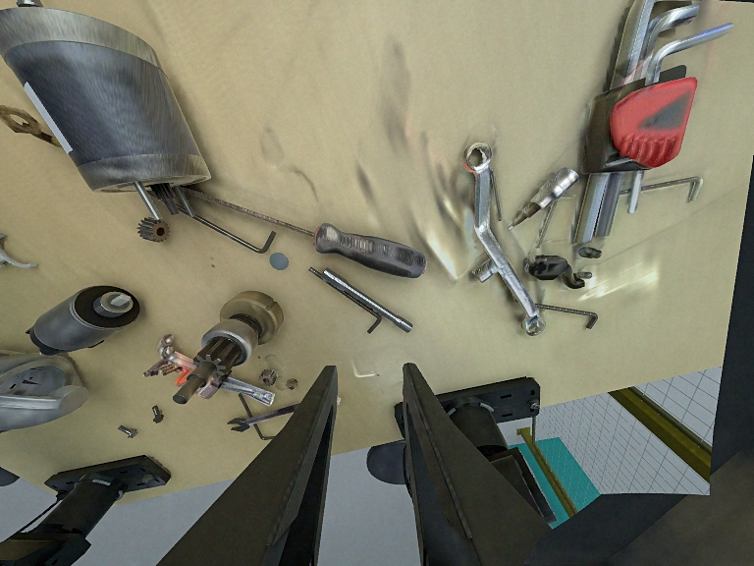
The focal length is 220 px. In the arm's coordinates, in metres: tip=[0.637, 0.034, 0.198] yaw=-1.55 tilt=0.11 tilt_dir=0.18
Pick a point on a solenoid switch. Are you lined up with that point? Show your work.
Solenoid switch: at (68, 332)
Where the gripper would land: (372, 264)
Offset right in the picture ≈ -0.283 m
Offset up in the picture ≈ -0.055 m
Picture right, in the arm's axes = (cos(yaw), sin(yaw)) = (cos(-1.55), sin(-1.55)) = (0.021, -1.000)
Picture up, in the arm's axes = (-sin(yaw), cos(yaw)) = (1.000, 0.021)
Move = offset right × picture right + offset up × picture up = -0.283 × (0.021, -1.000) + (-0.055) × (1.000, 0.021) = (-0.061, 0.282) m
New position = tip + move = (0.637, 0.034) + (-0.061, 0.282) = (0.576, 0.316) m
Distance to move = √((-0.061)² + 0.282²) = 0.289 m
Lined up (within 0.02 m)? 0.289 ≥ 0.02, so no
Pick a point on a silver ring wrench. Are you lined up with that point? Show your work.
Silver ring wrench: at (529, 309)
Where the gripper would land: (372, 264)
Offset right in the picture ≈ 0.166 m
Offset up in the picture ≈ -0.038 m
Picture right, in the arm's axes = (cos(yaw), sin(yaw)) = (cos(-1.55), sin(-1.55)) = (0.021, -1.000)
Picture up, in the arm's axes = (-sin(yaw), cos(yaw)) = (1.000, 0.021)
Move = offset right × picture right + offset up × picture up = 0.166 × (0.021, -1.000) + (-0.038) × (1.000, 0.021) = (-0.035, -0.167) m
New position = tip + move = (0.637, 0.034) + (-0.035, -0.167) = (0.602, -0.133) m
Distance to move = √((-0.035)² + (-0.167)²) = 0.171 m
Lined up (within 0.02 m)? 0.171 ≥ 0.02, so no
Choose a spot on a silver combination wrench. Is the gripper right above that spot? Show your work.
Silver combination wrench: at (252, 421)
Where the gripper would land: (372, 264)
Offset right in the picture ≈ -0.172 m
Offset up in the picture ≈ -0.241 m
Picture right, in the arm's axes = (cos(yaw), sin(yaw)) = (cos(-1.55), sin(-1.55)) = (0.021, -1.000)
Picture up, in the arm's axes = (-sin(yaw), cos(yaw)) = (1.000, 0.021)
Move = offset right × picture right + offset up × picture up = -0.172 × (0.021, -1.000) + (-0.241) × (1.000, 0.021) = (-0.245, 0.167) m
New position = tip + move = (0.637, 0.034) + (-0.245, 0.167) = (0.392, 0.201) m
Distance to move = √((-0.245)² + 0.167²) = 0.297 m
Lined up (within 0.02 m)? 0.297 ≥ 0.02, so no
